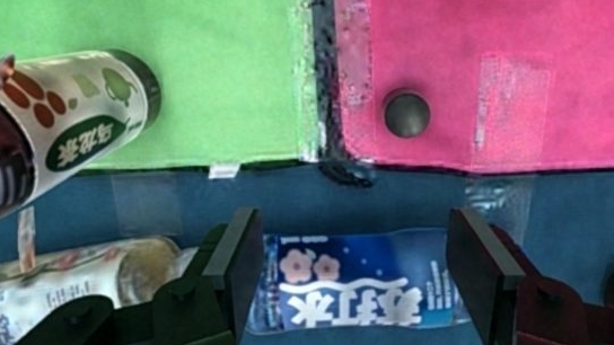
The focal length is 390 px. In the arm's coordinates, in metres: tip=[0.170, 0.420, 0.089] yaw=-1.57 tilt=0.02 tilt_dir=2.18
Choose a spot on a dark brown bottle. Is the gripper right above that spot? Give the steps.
Dark brown bottle: pixel (107, 106)
Where the gripper would land: (347, 112)
Error right in the picture: about -0.136 m
Error up in the picture: about 0.019 m
Picture right, in the arm's axes = (cos(yaw), sin(yaw)) = (cos(-1.57), sin(-1.57)) = (0.001, -1.000)
Picture up, in the arm's axes = (-sin(yaw), cos(yaw)) = (1.000, 0.001)
Move = error right * picture right + error up * picture up = -0.136 * (0.001, -1.000) + 0.019 * (1.000, 0.001) = (0.019, 0.136) m
Target = tip + move = (0.170, 0.420) + (0.019, 0.136) = (0.189, 0.556) m
Length of the move = sqrt(0.019^2 + 0.136^2) = 0.137 m
Lined up (within 0.02 m)? 0.137 >= 0.02, so no
